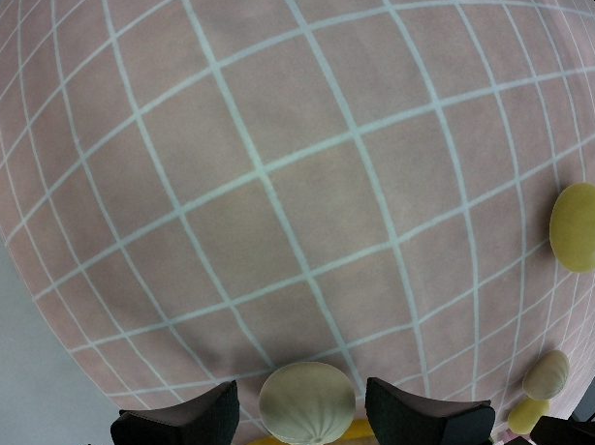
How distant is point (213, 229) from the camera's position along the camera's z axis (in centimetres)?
10.4

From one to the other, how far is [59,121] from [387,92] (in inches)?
6.30

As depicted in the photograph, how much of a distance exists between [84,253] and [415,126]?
17.3cm

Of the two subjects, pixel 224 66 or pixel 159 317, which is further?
pixel 159 317

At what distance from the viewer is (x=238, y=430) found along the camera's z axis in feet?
0.474

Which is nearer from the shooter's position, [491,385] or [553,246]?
[553,246]

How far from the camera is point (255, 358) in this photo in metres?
0.122

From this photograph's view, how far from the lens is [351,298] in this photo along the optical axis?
0.368 feet

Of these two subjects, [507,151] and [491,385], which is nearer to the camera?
[507,151]

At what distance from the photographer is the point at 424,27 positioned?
0.081m

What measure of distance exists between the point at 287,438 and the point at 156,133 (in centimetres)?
15.1

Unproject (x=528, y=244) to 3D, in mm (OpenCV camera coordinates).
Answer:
(133, 12, 106)

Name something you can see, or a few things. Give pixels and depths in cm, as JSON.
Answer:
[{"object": "white bun", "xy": [308, 392], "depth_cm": 9.8}, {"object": "yellow bun", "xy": [583, 227], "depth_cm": 7.5}]

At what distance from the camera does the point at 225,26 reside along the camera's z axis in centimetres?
8.1

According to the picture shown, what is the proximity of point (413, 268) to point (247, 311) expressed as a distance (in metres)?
0.078

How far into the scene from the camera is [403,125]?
93 millimetres

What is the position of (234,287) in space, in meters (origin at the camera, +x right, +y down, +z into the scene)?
(-0.028, 0.029, 0.110)

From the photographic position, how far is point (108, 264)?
0.108 m
